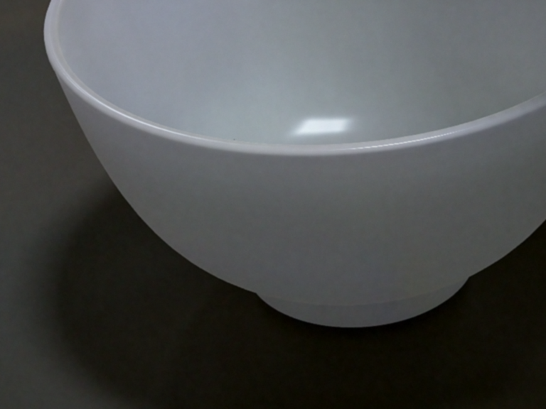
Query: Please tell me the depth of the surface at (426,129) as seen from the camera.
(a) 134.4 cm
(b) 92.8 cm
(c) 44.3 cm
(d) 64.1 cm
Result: (c)
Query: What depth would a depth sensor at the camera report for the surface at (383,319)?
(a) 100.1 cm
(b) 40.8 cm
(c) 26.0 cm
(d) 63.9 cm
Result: (b)
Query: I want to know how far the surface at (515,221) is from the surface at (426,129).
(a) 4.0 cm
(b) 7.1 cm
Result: (b)
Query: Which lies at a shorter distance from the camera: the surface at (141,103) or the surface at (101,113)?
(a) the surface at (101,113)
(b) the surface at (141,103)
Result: (a)
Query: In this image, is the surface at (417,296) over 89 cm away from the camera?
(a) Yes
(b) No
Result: (b)
